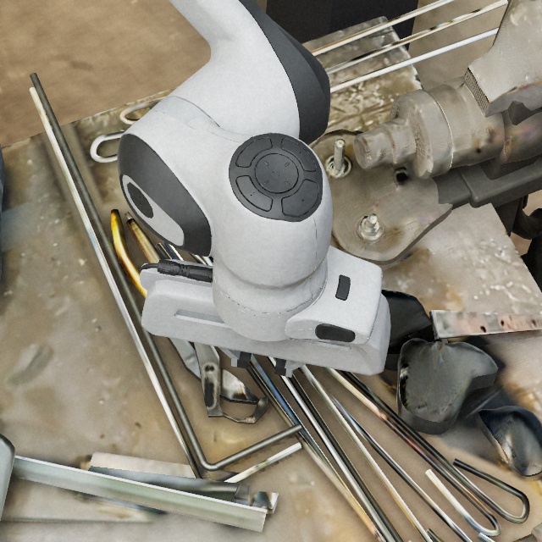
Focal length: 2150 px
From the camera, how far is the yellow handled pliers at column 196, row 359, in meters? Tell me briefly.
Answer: Somewhere near 1.93 metres.
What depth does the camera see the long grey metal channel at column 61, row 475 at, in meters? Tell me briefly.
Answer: 1.86 metres or so.
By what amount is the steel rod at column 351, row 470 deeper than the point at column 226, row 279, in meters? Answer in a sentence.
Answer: It's 0.25 metres farther away.
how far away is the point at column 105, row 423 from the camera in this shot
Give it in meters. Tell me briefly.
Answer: 1.90 metres, roughly.
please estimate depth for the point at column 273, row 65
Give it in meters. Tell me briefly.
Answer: Roughly 1.63 metres.
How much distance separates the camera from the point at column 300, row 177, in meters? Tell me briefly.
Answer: Estimated at 1.55 metres.
